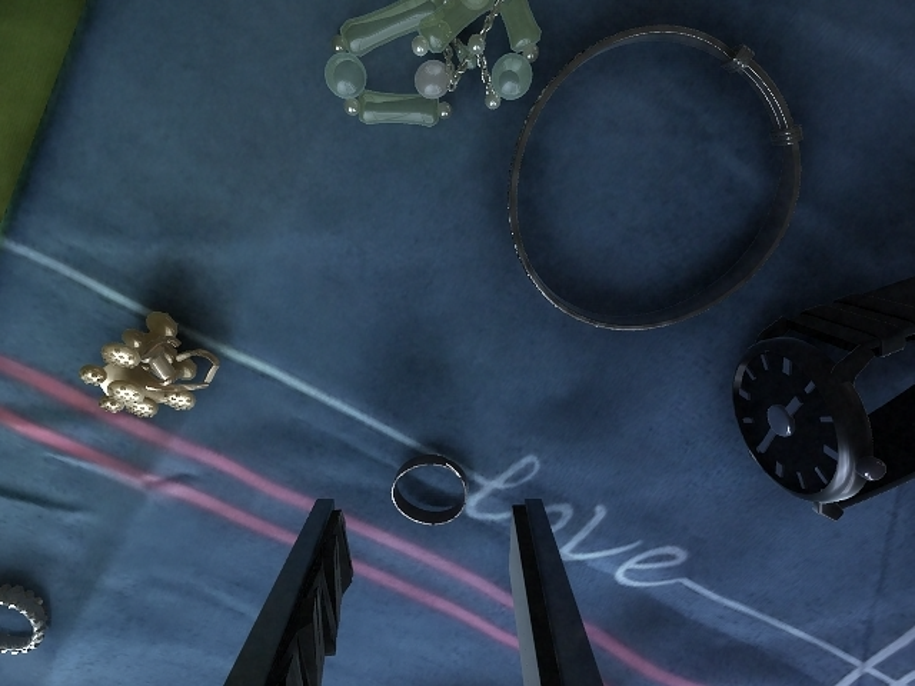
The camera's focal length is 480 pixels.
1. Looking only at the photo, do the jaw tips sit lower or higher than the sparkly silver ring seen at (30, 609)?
In the photo, the jaw tips appear higher than the sparkly silver ring seen at (30, 609).
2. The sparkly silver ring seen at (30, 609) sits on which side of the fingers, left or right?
Left.
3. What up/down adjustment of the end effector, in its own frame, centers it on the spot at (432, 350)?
The gripper's vertical error to the spot at (432, 350), expressed in its own frame, is 39 millimeters up.
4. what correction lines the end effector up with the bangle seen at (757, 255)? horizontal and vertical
71 millimeters right and 63 millimeters up, roughly.
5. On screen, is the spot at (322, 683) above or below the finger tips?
The spot at (322, 683) appears below the finger tips in the image.
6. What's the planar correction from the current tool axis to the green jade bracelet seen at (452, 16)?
The sideways and vertical offset from the gripper's axis to the green jade bracelet seen at (452, 16) is 6 millimeters right and 106 millimeters up.
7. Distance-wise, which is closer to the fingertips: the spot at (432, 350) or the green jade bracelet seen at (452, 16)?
Should be the spot at (432, 350).
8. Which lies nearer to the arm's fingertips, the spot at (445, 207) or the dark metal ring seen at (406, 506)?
That would be the dark metal ring seen at (406, 506).
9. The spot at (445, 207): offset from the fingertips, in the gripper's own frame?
Using the gripper's own axes, the move from the fingertips to the spot at (445, 207) is 4 millimeters right, 73 millimeters up and 19 millimeters forward.
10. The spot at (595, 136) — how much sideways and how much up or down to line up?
About 35 millimeters right and 87 millimeters up.
